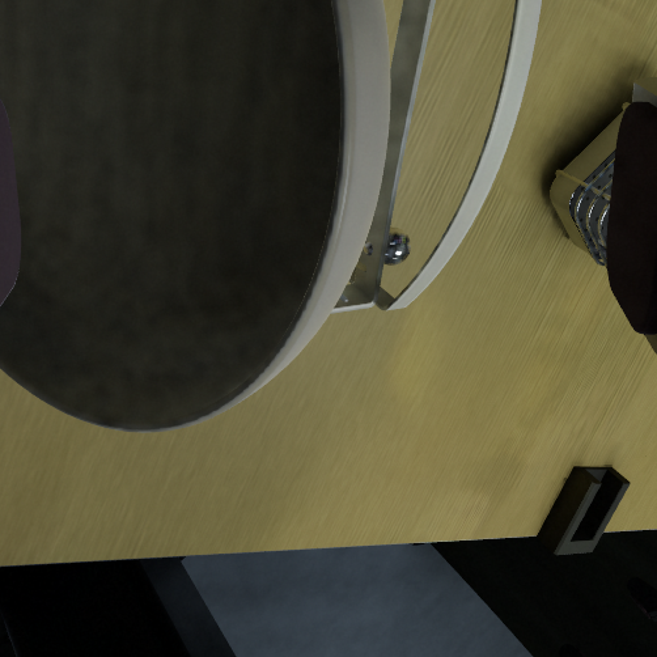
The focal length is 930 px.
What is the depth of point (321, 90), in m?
0.24
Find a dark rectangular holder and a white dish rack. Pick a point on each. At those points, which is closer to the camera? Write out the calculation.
Dark rectangular holder: at (581, 532), depth ≈ 81.2 cm
White dish rack: at (402, 100), depth ≈ 40.6 cm
Comparison: 40.6 < 81.2
Answer: white dish rack
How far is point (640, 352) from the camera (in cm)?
76.0
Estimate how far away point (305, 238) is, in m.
0.26
